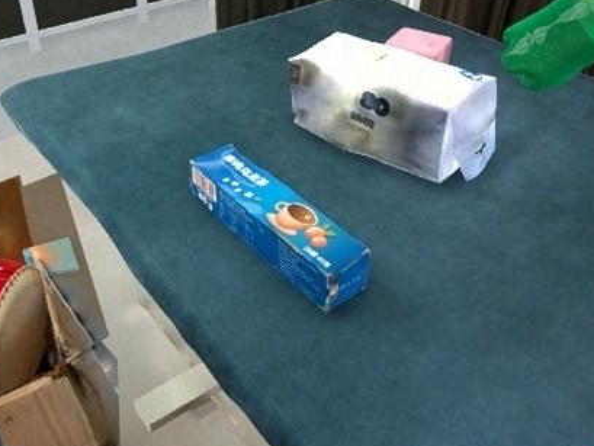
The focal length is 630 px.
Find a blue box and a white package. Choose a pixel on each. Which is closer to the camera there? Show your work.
Blue box: at (324, 263), depth ≈ 52.6 cm
White package: at (344, 90), depth ≈ 70.9 cm
Compare the depths: 52.6 < 70.9
Answer: blue box
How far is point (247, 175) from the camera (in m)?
0.634
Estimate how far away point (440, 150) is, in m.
0.667
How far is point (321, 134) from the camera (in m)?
0.753
